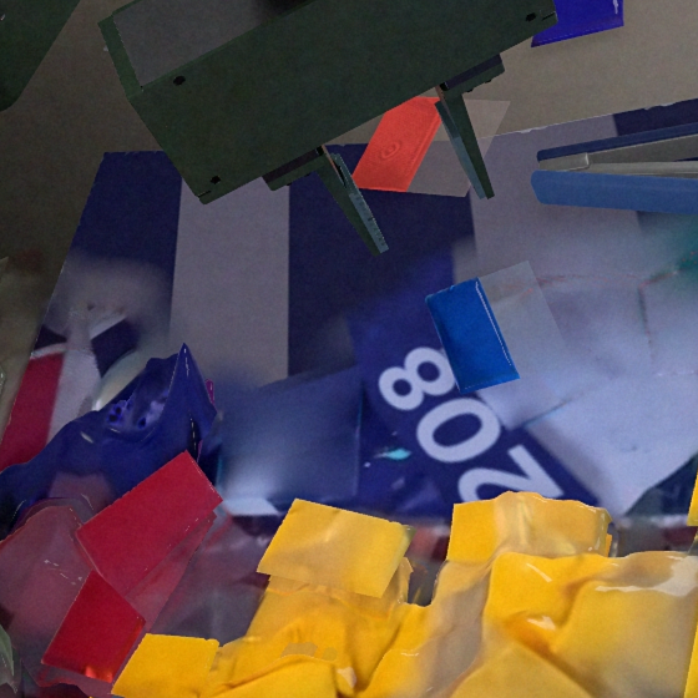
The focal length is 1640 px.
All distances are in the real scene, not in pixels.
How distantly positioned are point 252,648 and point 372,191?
0.25 metres

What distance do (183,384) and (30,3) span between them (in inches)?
9.95

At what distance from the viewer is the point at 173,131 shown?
23.52 inches

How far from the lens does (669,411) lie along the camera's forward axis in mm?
660

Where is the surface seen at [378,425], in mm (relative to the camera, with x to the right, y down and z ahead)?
(13, 33, 711)

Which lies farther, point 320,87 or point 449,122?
point 449,122

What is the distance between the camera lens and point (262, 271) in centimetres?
79.6

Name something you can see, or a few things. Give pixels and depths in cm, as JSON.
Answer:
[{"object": "dark blue packet", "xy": [89, 450], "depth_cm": 73.6}, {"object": "yellow packet", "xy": [175, 678], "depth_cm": 65.6}]

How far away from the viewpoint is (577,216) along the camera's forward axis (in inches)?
29.24

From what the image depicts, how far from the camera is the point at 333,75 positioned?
60.3 centimetres

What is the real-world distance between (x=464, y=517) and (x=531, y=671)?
91 millimetres

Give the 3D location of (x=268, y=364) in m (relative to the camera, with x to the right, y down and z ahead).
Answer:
(-0.037, 0.007, 0.757)

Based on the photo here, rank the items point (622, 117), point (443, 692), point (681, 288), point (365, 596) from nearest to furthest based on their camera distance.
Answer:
point (443, 692) < point (365, 596) < point (681, 288) < point (622, 117)

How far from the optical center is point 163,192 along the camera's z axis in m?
0.86

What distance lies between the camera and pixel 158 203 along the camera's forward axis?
0.85 metres

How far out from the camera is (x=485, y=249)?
2.463 feet

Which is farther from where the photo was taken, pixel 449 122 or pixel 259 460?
pixel 259 460

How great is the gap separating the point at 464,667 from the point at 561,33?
0.35 metres
